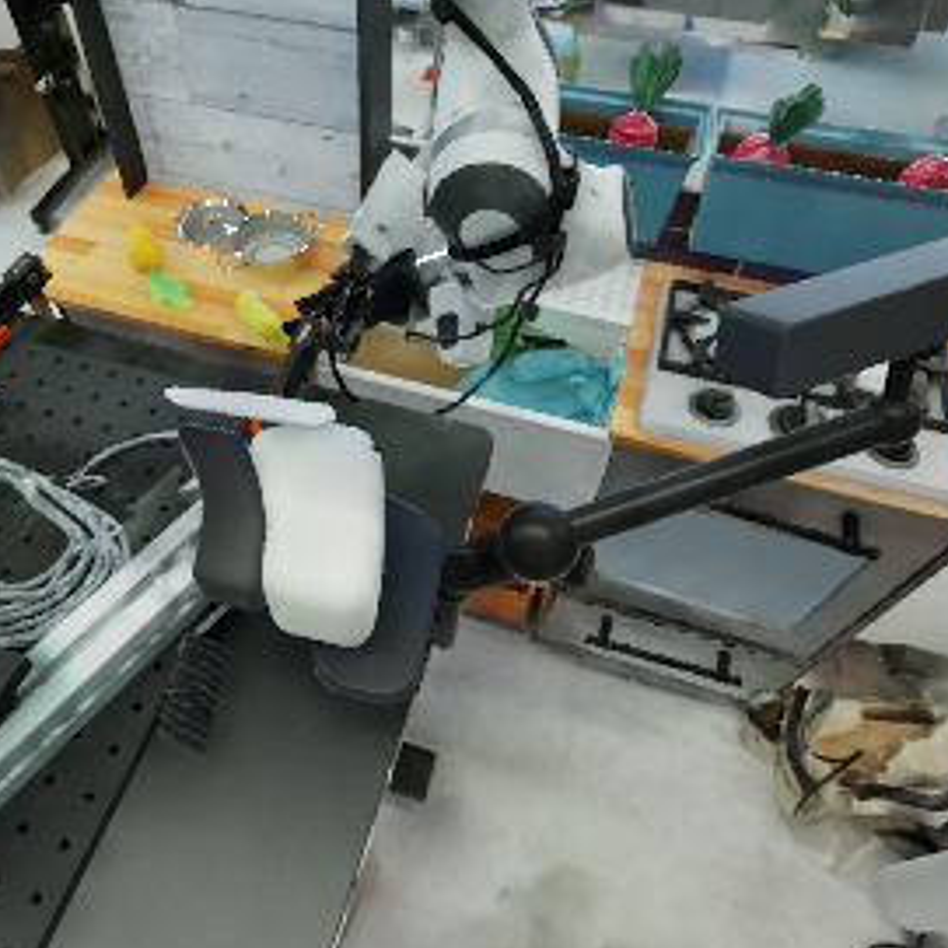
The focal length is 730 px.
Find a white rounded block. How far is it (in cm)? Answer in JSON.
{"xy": [316, 494], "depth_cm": 33.6}
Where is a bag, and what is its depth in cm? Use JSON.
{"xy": [904, 729], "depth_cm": 97.4}
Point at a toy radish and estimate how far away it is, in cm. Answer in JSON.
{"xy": [645, 78], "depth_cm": 73.7}
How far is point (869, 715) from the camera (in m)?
0.998
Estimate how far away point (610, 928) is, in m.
0.957
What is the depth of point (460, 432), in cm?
55.6
